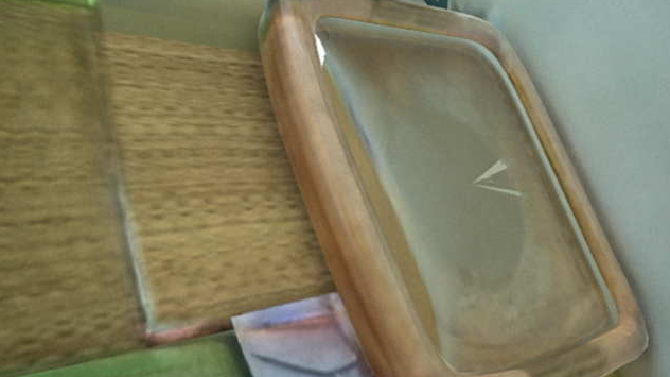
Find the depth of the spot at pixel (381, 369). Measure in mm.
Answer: 475 mm
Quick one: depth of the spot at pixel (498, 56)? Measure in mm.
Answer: 705 mm
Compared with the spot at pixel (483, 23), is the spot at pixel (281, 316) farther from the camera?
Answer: No
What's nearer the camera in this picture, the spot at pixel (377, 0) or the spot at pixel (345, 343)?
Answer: The spot at pixel (345, 343)
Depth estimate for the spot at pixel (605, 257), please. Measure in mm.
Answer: 656 mm
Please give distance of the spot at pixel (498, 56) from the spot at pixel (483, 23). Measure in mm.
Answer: 33 mm
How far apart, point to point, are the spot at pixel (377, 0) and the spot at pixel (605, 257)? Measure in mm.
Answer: 292 mm
